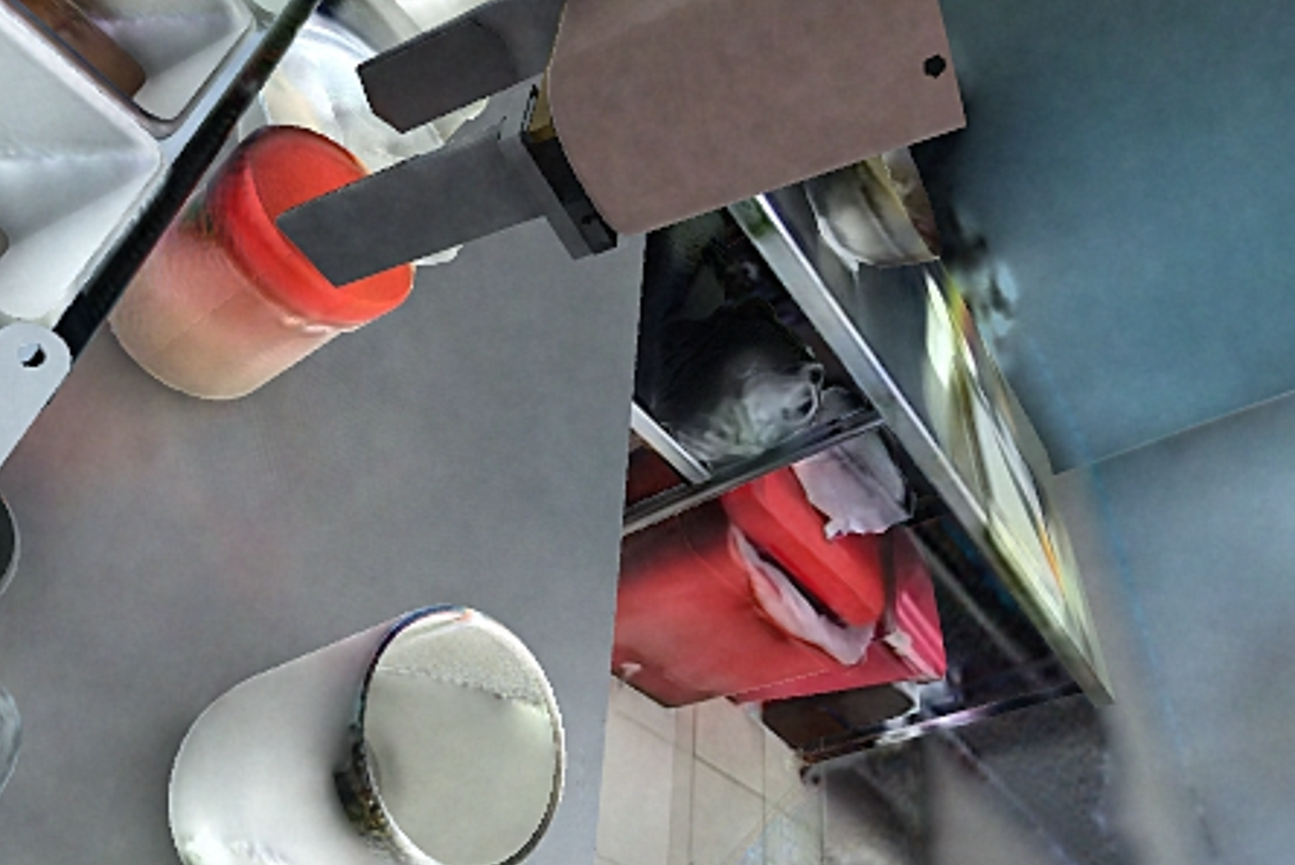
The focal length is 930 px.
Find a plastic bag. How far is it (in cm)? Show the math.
Position in the image: (769, 382)
Edge pixels: (652, 409), (814, 355)
Size in the image = sqrt((814 - 652)^2 + (409 - 355)^2) = 171 px
Physical size: about 26.2 cm
Depth = focal length * physical size / size in the image = 930 * 26.2 / 171 = 142.5 cm
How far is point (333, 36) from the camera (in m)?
0.416
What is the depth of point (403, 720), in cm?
35.8
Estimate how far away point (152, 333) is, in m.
0.325
